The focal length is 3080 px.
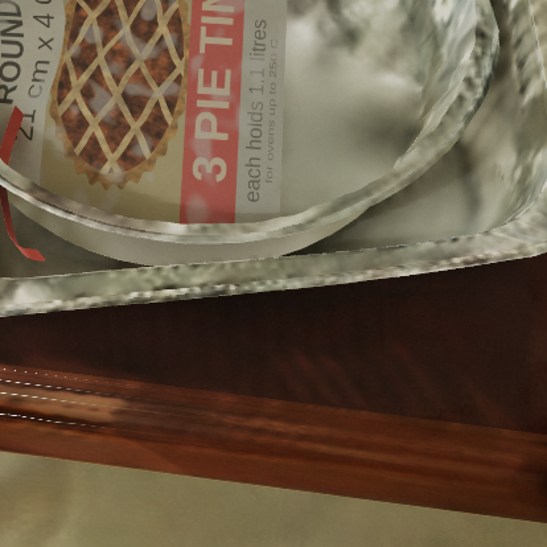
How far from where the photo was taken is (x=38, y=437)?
1.157 meters

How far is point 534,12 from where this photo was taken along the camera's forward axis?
115.5 cm

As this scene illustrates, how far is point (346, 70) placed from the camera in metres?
1.210

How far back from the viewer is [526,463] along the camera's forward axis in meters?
1.131

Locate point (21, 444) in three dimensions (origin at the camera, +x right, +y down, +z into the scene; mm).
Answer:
(-95, 65, 1162)

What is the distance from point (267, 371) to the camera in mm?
1146

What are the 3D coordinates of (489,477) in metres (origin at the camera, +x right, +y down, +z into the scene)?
(0.080, 0.075, 1.135)

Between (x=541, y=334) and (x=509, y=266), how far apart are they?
0.033 meters

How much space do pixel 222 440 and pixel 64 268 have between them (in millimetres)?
92

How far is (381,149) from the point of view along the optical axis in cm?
119.1

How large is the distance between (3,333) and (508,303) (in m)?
0.190

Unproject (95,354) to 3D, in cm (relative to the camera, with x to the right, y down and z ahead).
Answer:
(-6.6, 3.0, 115.1)

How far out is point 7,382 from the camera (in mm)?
1147

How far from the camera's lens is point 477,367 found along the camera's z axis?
1146 millimetres

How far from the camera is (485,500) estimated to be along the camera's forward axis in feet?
3.752
